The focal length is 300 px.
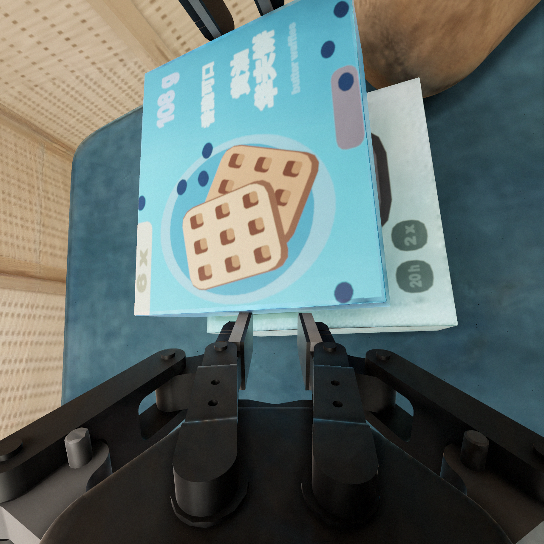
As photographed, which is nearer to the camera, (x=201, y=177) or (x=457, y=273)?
(x=201, y=177)

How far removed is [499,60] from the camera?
0.886 ft

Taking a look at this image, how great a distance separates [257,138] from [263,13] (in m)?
0.074

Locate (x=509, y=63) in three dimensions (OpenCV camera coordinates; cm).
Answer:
(21.3, -18.6, 26.6)

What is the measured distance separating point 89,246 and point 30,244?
43.6cm

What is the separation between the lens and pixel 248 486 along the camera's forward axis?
59 millimetres

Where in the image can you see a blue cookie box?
(233, 167)

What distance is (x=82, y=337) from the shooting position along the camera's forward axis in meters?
0.402

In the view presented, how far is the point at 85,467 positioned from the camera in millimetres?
71

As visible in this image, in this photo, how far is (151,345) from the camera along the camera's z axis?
1.163ft

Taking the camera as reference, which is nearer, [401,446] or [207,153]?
[401,446]

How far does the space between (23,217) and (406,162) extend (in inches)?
35.59

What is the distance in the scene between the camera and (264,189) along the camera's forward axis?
0.145 meters

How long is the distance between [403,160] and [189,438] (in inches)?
7.65

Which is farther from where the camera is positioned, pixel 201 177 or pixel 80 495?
pixel 201 177

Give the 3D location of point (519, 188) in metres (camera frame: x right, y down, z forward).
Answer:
(0.203, -0.068, 0.244)

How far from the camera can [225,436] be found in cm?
6.1

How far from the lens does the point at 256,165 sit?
0.149 metres
